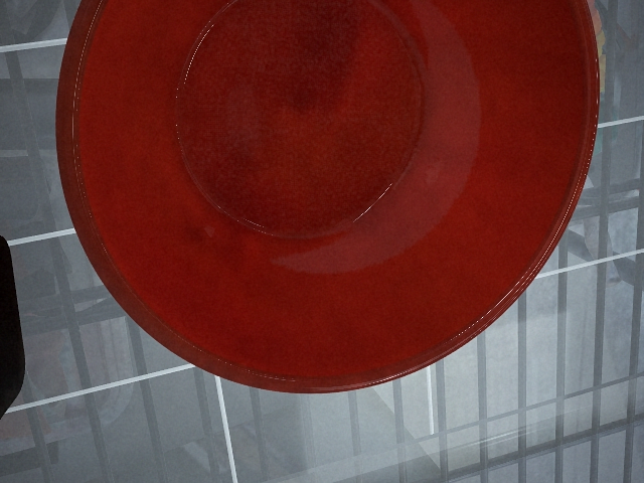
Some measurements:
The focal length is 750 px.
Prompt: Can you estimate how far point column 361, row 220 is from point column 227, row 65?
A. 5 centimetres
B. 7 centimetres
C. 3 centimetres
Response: B

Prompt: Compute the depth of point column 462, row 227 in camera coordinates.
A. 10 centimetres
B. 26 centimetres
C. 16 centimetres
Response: B

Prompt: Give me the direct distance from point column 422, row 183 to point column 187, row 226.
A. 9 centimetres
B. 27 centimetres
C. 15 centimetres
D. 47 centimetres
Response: A

